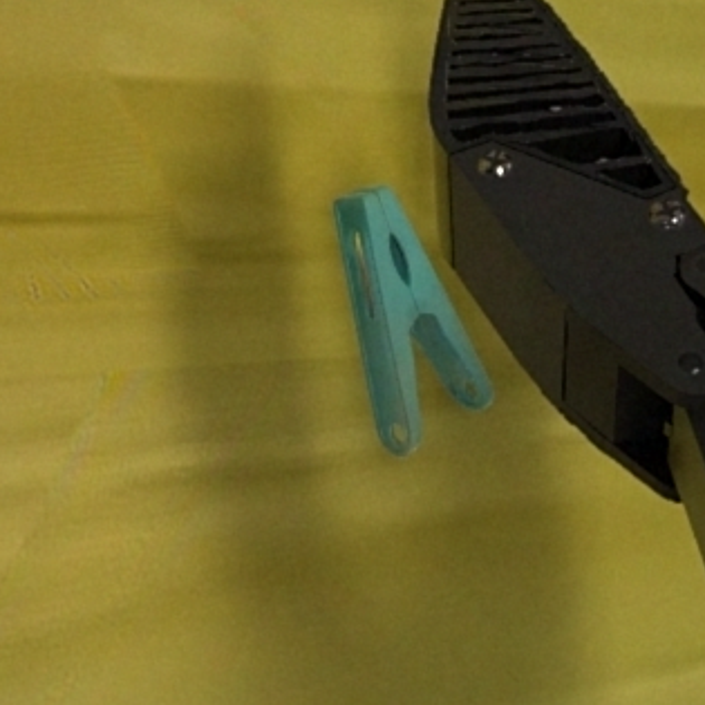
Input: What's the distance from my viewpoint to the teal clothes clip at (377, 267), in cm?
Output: about 37.5 centimeters
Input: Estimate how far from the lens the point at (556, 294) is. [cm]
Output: about 22.8 centimeters
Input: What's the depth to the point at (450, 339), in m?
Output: about 0.387 meters
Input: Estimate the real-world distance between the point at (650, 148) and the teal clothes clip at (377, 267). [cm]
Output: about 14.0 centimeters
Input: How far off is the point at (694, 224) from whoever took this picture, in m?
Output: about 0.232 meters
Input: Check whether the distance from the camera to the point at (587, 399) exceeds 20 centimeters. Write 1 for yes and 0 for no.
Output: 1
